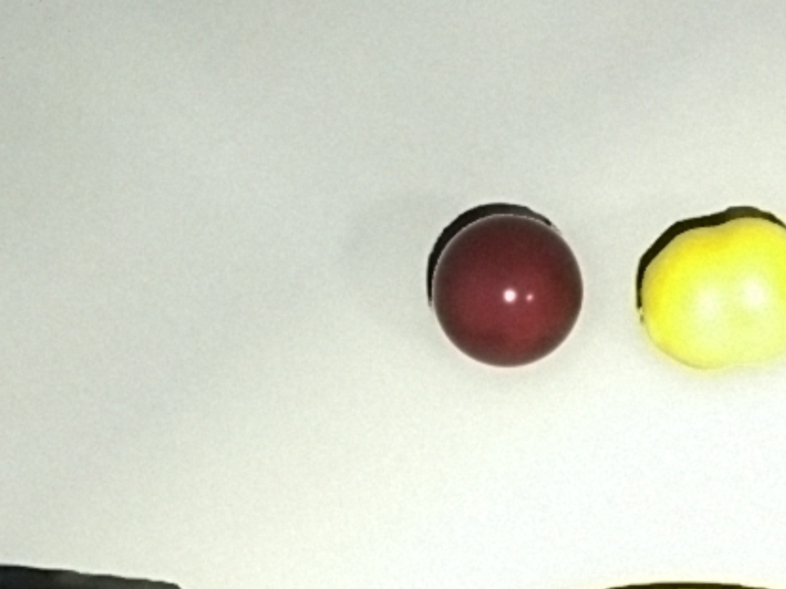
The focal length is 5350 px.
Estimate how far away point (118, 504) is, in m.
1.83
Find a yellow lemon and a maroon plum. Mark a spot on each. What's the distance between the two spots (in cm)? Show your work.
Yellow lemon: at (733, 315), depth ≈ 175.4 cm
Maroon plum: at (516, 283), depth ≈ 176.6 cm
Difference across the image ≈ 7.2 cm
Depth difference = 176.6 − 175.4 = 1.2 cm
Distance = √(difference across the image² + depth difference²) = √(7.2² + 1.2²) = 7.3 cm
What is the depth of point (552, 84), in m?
1.83
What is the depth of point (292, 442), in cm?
182.2
